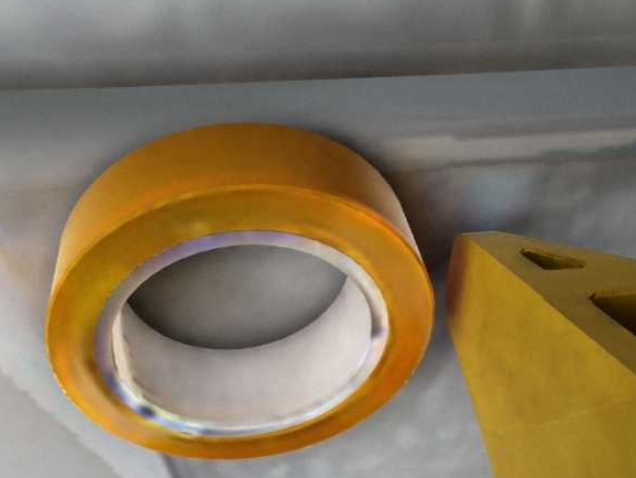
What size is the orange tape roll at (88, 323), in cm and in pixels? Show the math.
Physical size ≈ 4.5 cm
Opposite edges: (51, 290), (432, 290)
Apparent size = 432 - 51 = 381 px
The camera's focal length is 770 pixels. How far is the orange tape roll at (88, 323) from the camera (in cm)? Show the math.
Depth = focal length × physical size / apparent size = 770 × 4.5 / 381 = 9.1 cm
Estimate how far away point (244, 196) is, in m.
0.082
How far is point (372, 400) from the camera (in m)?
0.103
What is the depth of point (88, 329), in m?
0.092
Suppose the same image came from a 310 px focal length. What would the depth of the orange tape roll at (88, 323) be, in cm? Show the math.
Depth = focal length × physical size / apparent size = 310 × 4.5 / 381 = 3.7 cm
